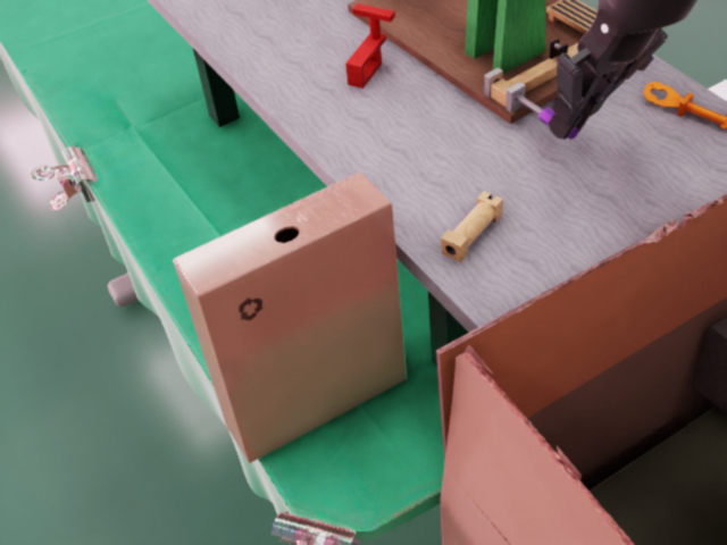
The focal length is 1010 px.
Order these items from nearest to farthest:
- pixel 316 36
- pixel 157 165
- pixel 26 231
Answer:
pixel 316 36 < pixel 157 165 < pixel 26 231

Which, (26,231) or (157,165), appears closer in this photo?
(157,165)

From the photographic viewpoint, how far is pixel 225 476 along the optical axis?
68.31 inches

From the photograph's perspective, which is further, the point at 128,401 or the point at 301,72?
the point at 128,401

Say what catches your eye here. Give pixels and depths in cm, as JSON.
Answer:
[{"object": "small brown cardboard box", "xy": [299, 344], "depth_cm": 88.4}, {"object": "silver binder clip", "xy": [80, 167], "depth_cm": 126.5}]

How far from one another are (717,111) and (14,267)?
157.1 cm

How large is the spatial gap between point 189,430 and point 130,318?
0.311 m

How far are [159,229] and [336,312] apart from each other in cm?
38.2

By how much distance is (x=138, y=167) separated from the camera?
1268 mm

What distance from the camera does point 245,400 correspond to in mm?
894

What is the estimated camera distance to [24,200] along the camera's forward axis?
7.432 feet

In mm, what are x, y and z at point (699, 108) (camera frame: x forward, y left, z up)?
(976, -323, 158)

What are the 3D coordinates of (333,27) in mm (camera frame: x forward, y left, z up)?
(1141, 34, 276)

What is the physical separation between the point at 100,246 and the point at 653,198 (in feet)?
4.843

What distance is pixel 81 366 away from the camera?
75.86 inches

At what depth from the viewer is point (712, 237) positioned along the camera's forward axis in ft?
2.890

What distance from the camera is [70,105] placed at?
1.368 metres

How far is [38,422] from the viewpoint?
184.4cm
